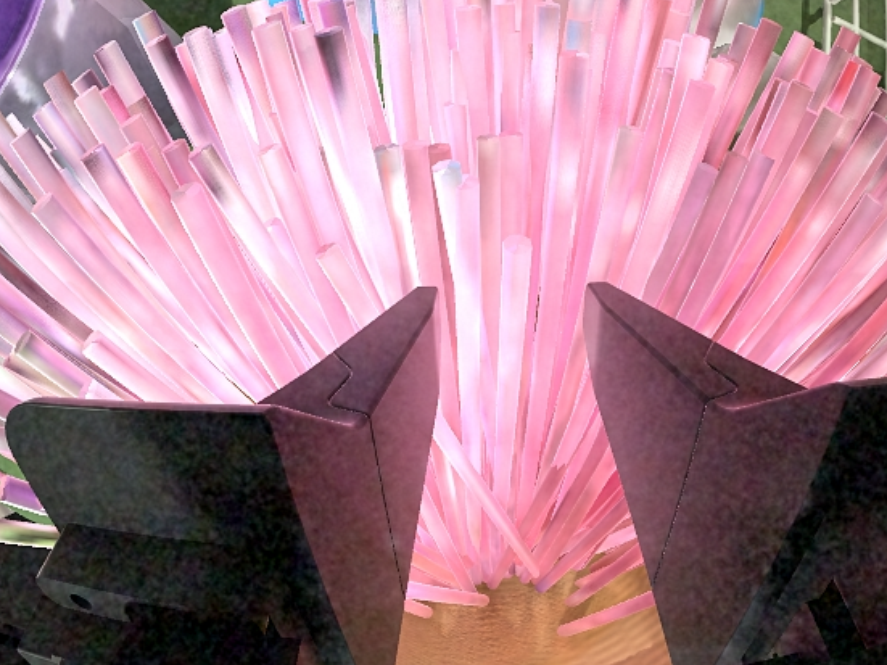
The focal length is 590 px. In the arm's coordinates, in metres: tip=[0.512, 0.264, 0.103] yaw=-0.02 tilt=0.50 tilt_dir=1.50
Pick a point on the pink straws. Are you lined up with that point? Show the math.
Pink straws: pixel (683, 287)
Where the gripper would land: (503, 308)
Offset right in the image ≈ 0.052 m
Offset up in the image ≈ 0.005 m
Image right, in the arm's axes = (cos(yaw), sin(yaw)) = (cos(-0.02), sin(-0.02)) = (1.000, -0.020)
Image up, in the arm's axes = (-sin(yaw), cos(yaw)) = (0.020, 1.000)
Move = offset right × image right + offset up × image up = 0.052 × (1.000, -0.020) + 0.005 × (0.020, 1.000) = (0.052, 0.004) m
Target = tip + move = (0.512, 0.264) + (0.052, 0.004) = (0.564, 0.268) m
Length of the move = √(0.052² + 0.004²) = 0.052 m
Lined up (within 0.02 m)? 0.052 ≥ 0.02, so no
